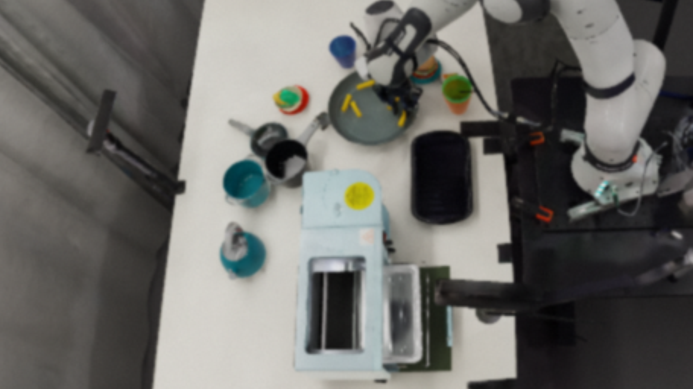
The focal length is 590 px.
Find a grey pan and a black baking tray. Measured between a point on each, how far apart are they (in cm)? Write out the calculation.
Grey pan: at (376, 123), depth ≈ 155.5 cm
Black baking tray: at (444, 172), depth ≈ 145.0 cm
Offset across the image ≈ 21.0 cm
Depth offset = 155.5 − 145.0 = 10.5 cm
Distance = √(offset across the image² + depth offset²) = √(21.0² + 10.5²) = 23.5 cm
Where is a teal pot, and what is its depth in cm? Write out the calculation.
Pixel: (239, 183)
Opposite edges: (246, 156), (246, 208)
Apparent span = 208 − 156 = 52 px
Physical span ≈ 13.6 cm
Distance from the camera = focal length × physical span / apparent span = 590 × 13.6 / 52 = 154.3 cm
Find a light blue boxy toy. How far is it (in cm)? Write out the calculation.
Pixel: (339, 257)
Opposite edges: (373, 175), (373, 379)
Apparent span = 379 − 175 = 204 px
Physical span ≈ 44.2 cm
Distance from the camera = focal length × physical span / apparent span = 590 × 44.2 / 204 = 127.8 cm
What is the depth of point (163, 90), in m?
2.49
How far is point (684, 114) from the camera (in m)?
1.26
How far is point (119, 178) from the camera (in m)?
2.08
